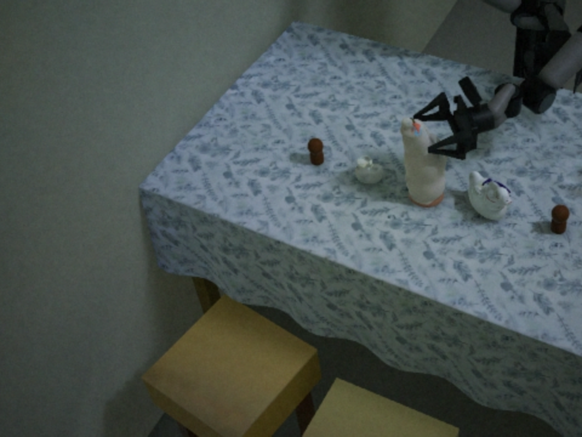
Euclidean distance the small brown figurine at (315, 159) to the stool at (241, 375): 0.52 m
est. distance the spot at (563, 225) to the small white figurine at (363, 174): 0.44 m
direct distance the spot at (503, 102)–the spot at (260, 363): 0.80 m
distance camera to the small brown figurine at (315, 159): 1.99 m
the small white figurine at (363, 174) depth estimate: 1.93 m
